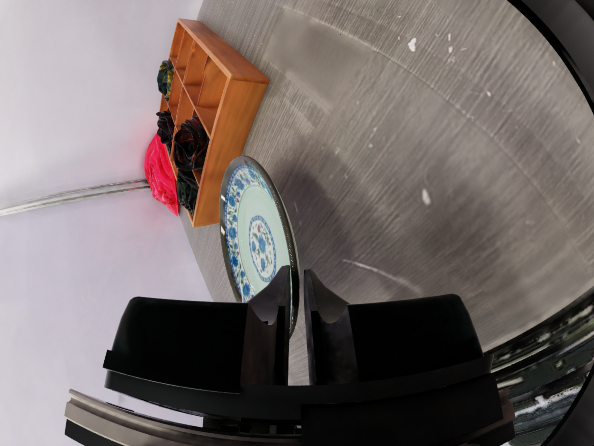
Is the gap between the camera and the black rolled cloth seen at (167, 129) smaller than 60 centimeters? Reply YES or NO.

YES

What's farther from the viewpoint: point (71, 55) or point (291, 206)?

point (71, 55)

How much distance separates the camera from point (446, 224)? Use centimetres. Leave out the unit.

15.0

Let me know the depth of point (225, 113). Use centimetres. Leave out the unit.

26.8

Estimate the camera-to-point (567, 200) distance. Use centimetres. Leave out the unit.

8.5

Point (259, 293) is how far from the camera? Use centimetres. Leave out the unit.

9.9

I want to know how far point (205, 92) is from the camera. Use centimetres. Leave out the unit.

31.5

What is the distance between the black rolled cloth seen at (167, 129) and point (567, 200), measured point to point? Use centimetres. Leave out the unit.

55.9

